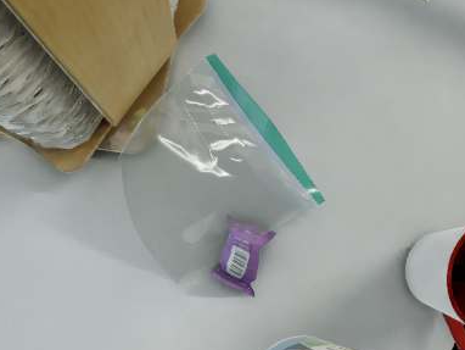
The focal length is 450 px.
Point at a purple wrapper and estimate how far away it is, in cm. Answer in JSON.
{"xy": [241, 271], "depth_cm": 40.3}
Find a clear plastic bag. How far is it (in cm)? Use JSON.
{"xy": [174, 153], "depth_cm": 36.5}
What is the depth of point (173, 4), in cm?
35.6
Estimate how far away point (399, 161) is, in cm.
43.1
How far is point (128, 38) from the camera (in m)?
0.290
